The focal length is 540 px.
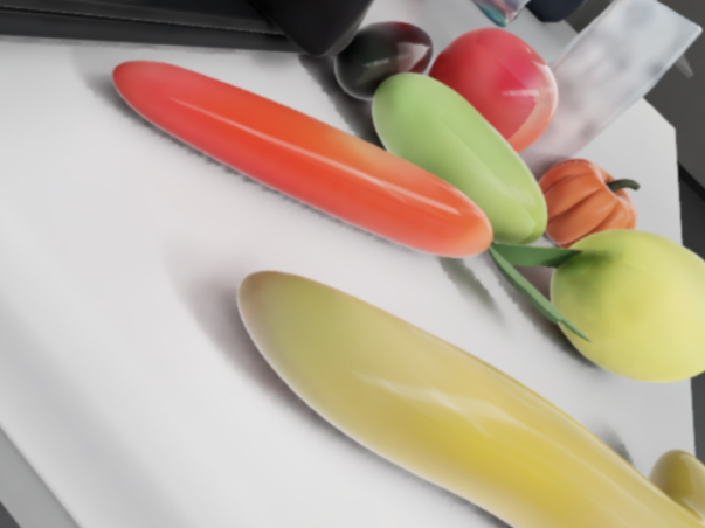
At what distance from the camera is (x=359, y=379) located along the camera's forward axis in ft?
0.426

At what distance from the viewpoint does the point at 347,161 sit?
190mm

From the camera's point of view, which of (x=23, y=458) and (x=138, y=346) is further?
(x=138, y=346)

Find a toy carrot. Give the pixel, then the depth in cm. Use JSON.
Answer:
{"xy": [381, 180], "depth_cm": 19.7}

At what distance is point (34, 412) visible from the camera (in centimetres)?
10.6

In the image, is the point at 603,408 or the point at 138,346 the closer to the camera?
the point at 138,346

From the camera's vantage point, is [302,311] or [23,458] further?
[302,311]

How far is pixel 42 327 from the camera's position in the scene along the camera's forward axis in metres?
0.117

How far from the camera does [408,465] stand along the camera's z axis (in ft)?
0.468

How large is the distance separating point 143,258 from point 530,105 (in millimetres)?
229

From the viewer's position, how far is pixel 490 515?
6.76 inches

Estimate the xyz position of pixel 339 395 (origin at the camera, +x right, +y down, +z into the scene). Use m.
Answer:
(-0.004, 0.032, 0.131)

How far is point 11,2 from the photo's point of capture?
0.147 meters

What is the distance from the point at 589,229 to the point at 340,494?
240 millimetres

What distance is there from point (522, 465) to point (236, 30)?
0.195 m

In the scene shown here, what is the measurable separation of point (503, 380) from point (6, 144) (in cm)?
14.9

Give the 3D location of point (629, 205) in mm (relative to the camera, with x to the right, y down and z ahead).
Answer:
(158, -34, 331)

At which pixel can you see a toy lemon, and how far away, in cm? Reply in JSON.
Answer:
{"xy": [661, 297], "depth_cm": 23.1}

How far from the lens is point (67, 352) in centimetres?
11.8
